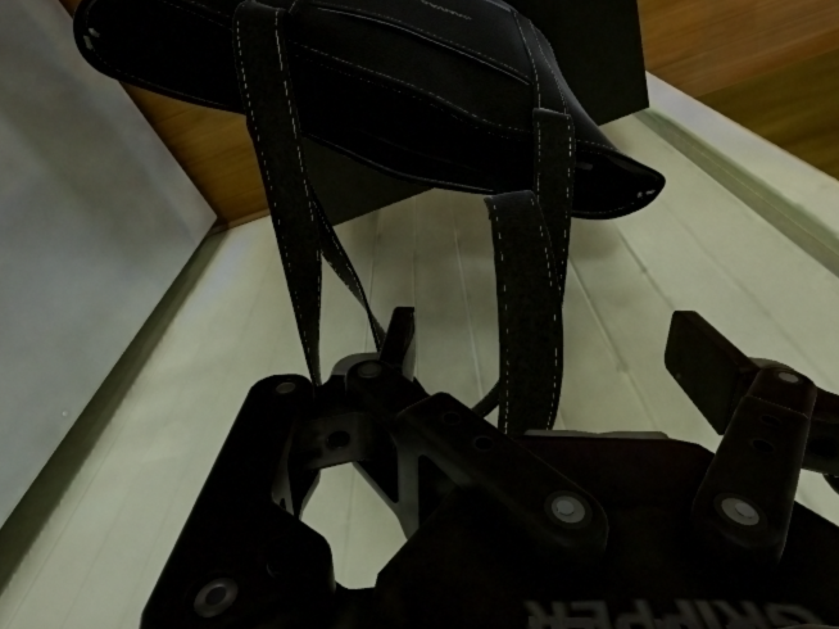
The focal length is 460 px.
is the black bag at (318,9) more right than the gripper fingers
No.
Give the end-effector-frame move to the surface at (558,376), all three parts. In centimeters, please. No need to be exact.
2 cm right / 5 cm down / 4 cm forward.
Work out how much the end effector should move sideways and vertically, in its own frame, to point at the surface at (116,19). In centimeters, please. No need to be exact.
28 cm left / 13 cm up.
